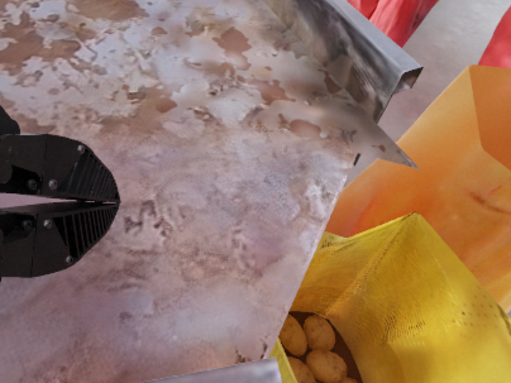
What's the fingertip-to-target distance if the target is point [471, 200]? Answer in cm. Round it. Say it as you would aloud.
Forty-two centimetres.

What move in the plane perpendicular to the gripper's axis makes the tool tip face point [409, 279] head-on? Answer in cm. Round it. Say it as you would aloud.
Twenty-four centimetres to the right, then nine centimetres down.

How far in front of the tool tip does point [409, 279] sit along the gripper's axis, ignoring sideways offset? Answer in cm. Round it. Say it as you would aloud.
Twenty-five centimetres.

